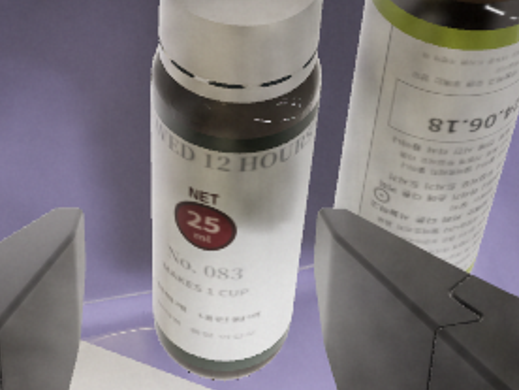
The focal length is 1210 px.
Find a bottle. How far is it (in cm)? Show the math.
Pixel: (215, 306)
Opposite edges: (152, 211), (304, 220)
Size in the image = sqrt((304 - 152)^2 + (220 - 211)^2) = 152 px
True size ≈ 2.3 cm
Depth = focal length * true size / size in the image = 1210 * 2.3 / 152 = 18.3 cm
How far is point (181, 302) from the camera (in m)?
0.192
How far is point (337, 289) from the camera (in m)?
0.153
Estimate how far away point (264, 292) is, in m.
0.189
